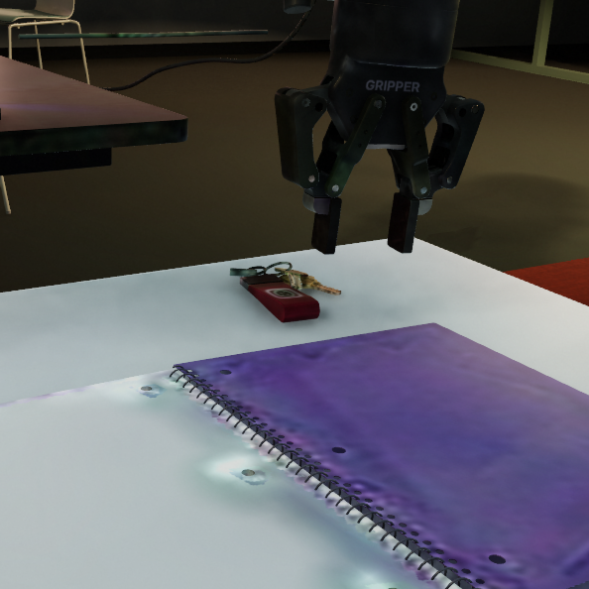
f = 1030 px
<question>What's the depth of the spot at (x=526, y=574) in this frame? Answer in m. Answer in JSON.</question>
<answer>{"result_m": 0.425}</answer>
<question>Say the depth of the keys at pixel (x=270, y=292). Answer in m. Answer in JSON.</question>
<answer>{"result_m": 0.740}</answer>
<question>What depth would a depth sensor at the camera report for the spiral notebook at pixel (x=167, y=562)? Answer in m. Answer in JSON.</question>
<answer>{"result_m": 0.416}</answer>
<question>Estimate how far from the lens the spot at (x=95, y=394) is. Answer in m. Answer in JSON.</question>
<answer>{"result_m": 0.562}</answer>
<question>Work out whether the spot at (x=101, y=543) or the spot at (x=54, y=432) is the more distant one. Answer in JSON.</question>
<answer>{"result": "spot at (x=54, y=432)"}</answer>
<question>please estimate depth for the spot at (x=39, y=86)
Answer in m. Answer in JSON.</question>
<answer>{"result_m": 0.999}</answer>
